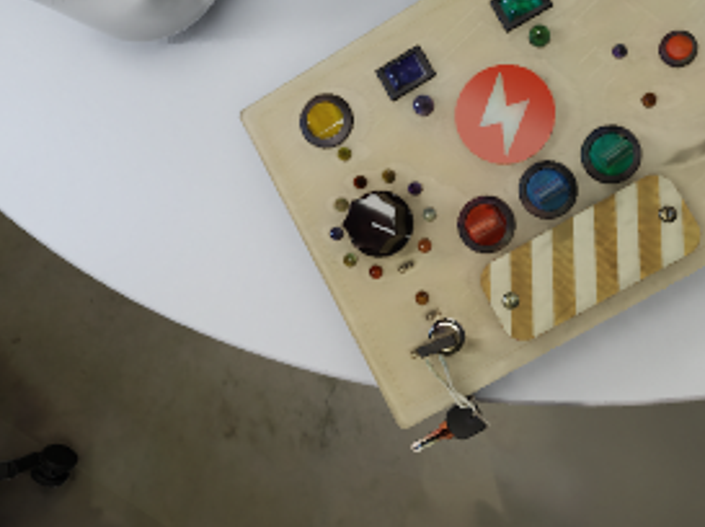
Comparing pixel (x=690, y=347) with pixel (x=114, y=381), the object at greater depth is pixel (x=114, y=381).
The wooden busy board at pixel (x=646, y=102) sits 21.8 centimeters from the camera.
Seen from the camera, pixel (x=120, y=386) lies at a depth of 119.7 centimeters.
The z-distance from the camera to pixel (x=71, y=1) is 26.6 centimeters.
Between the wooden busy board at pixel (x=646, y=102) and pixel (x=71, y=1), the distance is 23.3 centimeters.
